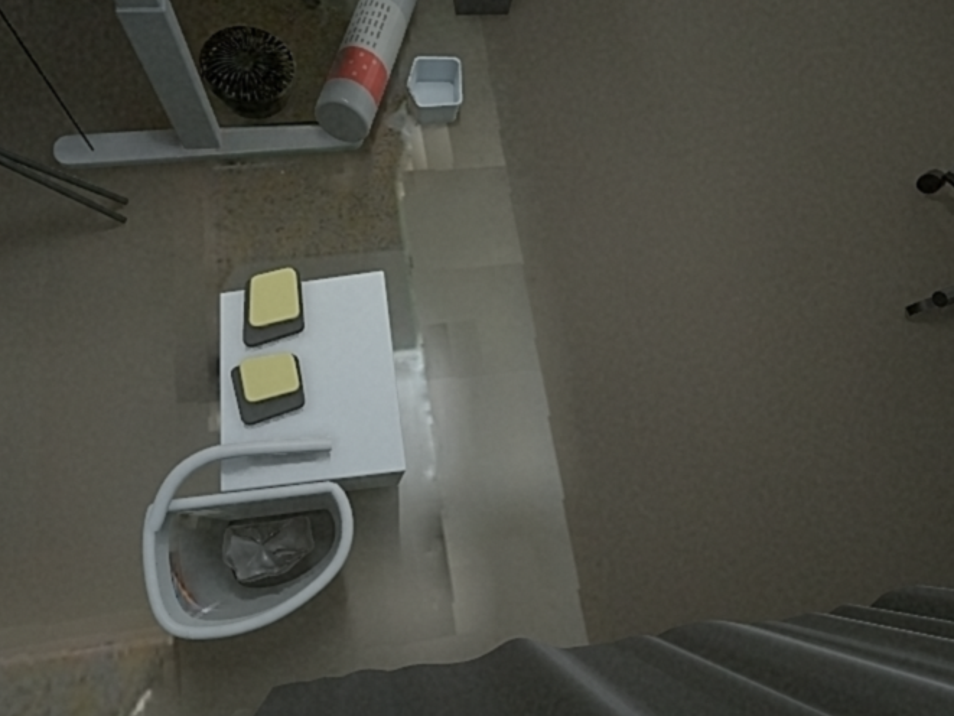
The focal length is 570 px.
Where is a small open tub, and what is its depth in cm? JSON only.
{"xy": [435, 107], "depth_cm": 132.5}
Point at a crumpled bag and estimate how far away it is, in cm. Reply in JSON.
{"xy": [269, 549], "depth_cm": 91.9}
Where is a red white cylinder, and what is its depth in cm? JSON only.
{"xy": [370, 59], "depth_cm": 124.6}
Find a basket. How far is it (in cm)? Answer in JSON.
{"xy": [172, 560], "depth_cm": 85.4}
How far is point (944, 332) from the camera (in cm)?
139.7
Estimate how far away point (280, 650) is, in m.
1.07
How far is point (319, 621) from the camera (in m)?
1.09
